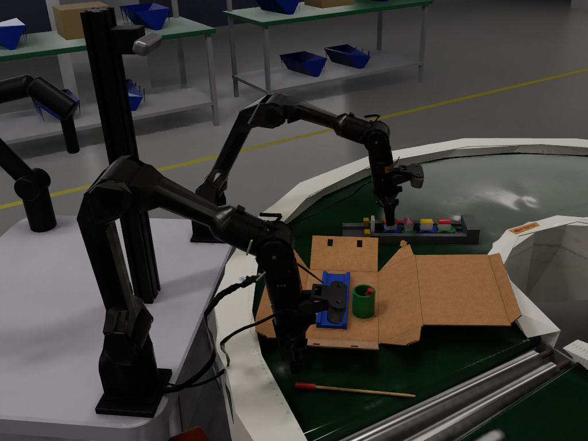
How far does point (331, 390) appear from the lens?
1.043 m

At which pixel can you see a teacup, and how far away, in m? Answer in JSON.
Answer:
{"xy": [367, 304], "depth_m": 1.200}

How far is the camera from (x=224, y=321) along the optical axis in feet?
3.836

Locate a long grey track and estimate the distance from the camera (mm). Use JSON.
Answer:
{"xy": [468, 224], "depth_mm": 1475}

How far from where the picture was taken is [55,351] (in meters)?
1.198

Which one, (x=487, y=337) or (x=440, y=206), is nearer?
(x=487, y=337)

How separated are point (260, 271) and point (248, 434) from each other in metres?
0.517

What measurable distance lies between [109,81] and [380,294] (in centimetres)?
70.3

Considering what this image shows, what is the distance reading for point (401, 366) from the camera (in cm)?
109.2

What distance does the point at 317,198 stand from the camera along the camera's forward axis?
67.27 inches

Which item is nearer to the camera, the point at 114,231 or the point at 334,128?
the point at 114,231

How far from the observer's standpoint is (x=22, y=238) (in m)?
1.619

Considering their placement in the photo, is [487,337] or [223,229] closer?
[223,229]

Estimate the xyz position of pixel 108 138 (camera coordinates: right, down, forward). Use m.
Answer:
(-0.362, -0.161, 1.149)

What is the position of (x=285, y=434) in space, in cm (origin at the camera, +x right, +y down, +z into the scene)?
(-1.3, 33.3, 91.5)

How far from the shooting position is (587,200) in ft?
5.481

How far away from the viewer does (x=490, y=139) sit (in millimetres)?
2018

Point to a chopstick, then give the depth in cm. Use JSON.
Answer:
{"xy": [310, 386], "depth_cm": 104.0}

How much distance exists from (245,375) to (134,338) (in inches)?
7.94

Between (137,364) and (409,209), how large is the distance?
918 mm
